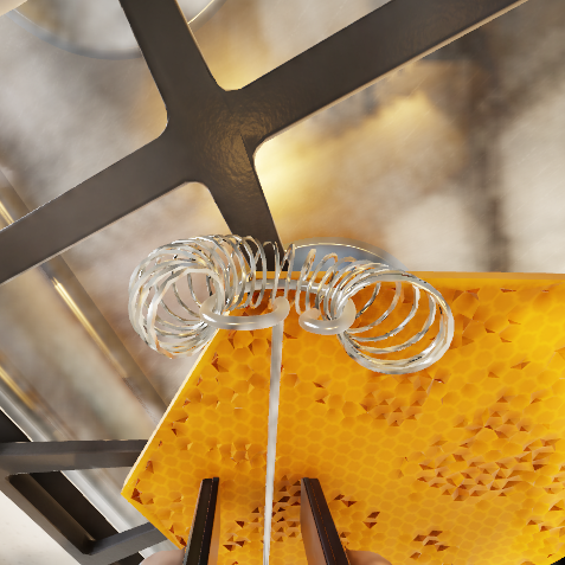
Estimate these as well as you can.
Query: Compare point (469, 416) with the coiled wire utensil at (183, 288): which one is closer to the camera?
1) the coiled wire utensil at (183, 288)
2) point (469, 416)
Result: 1)
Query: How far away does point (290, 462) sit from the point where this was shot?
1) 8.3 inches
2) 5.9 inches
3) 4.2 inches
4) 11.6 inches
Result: 3)
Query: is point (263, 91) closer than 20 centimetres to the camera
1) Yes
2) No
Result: 1)
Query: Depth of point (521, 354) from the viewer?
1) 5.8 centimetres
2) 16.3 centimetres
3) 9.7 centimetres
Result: 3)
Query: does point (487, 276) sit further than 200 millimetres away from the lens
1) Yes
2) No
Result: 2)
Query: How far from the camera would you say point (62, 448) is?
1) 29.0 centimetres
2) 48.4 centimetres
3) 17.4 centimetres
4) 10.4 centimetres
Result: 4)
